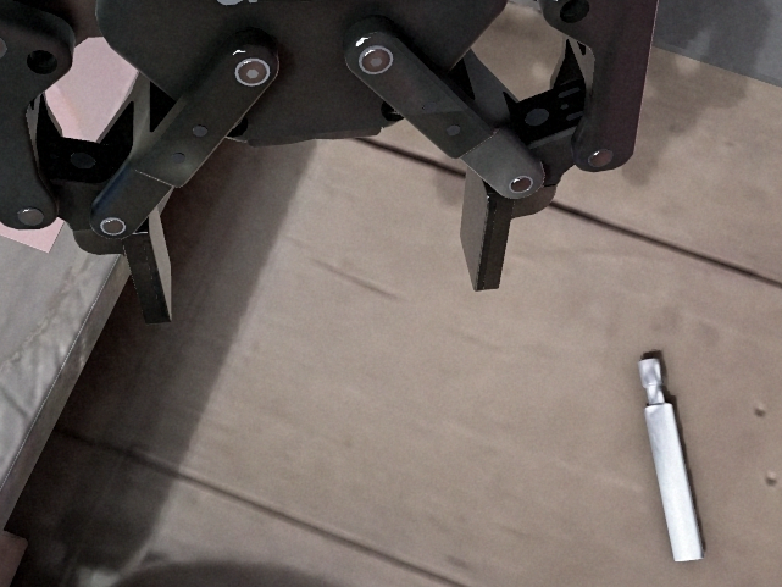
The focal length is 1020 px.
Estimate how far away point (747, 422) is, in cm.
45.5
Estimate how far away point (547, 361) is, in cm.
46.4
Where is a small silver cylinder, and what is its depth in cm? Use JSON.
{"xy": [692, 543], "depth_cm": 43.0}
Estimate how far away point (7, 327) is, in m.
0.362
